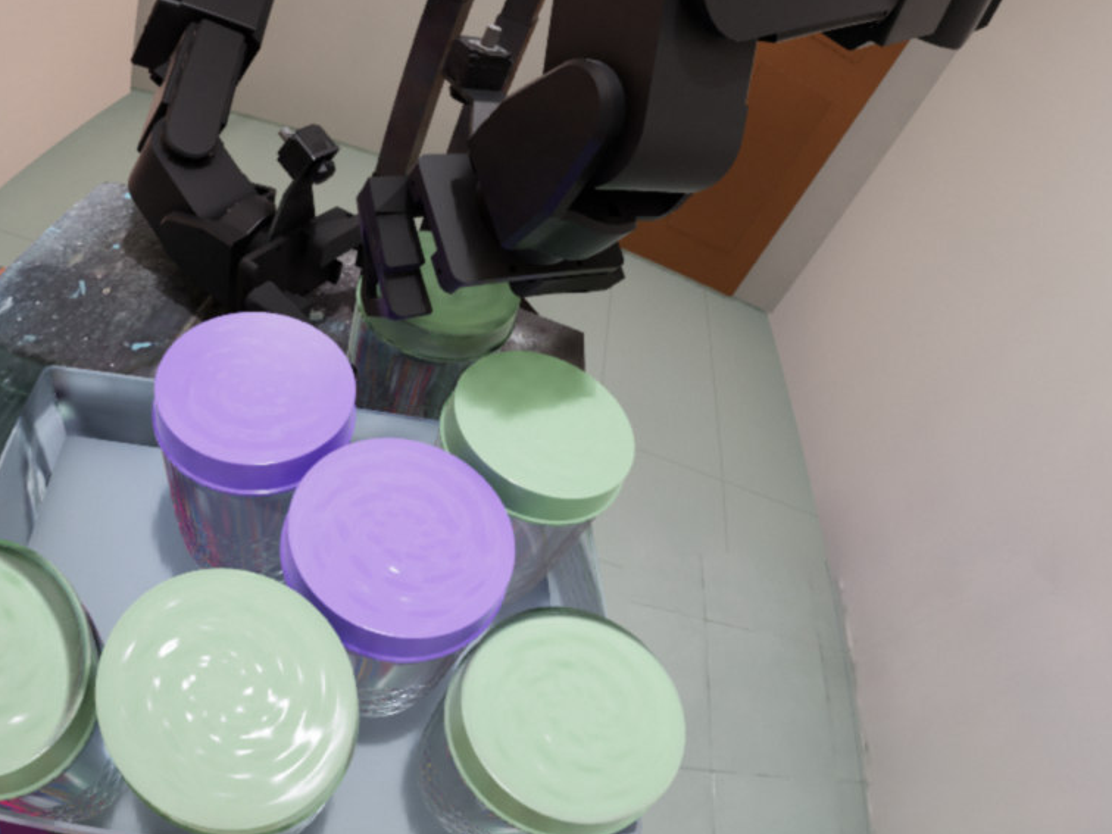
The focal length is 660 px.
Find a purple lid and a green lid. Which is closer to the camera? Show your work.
Purple lid: pixel (390, 511), depth ≈ 25.5 cm
Green lid: pixel (534, 444), depth ≈ 30.0 cm
Depths: 25.5 < 30.0
Closer: purple lid
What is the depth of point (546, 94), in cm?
21.2
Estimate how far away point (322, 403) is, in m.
0.272
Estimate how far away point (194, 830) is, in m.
0.171
